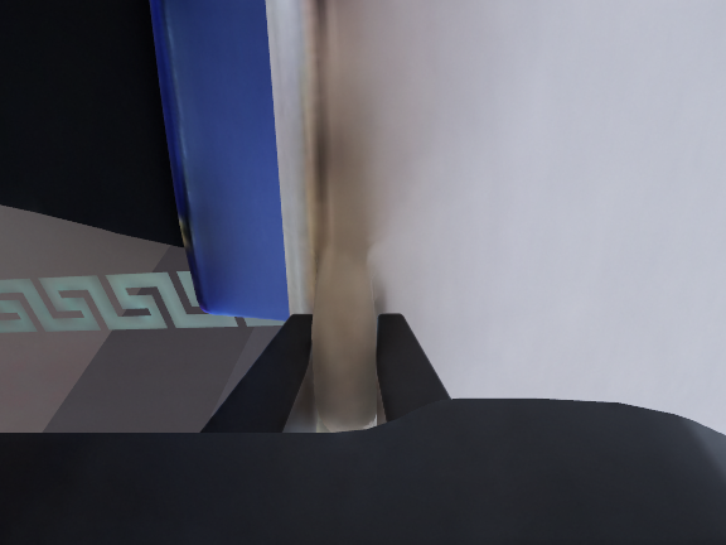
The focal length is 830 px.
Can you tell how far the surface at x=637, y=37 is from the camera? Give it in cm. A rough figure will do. 14 centimetres.
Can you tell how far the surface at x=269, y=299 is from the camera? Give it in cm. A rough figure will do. 34 centimetres.
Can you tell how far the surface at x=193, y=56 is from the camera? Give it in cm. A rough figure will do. 28 centimetres.
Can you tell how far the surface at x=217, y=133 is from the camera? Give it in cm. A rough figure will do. 30 centimetres.
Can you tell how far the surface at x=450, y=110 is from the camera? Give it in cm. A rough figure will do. 13 centimetres.
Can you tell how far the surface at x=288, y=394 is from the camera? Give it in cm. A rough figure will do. 11 centimetres.
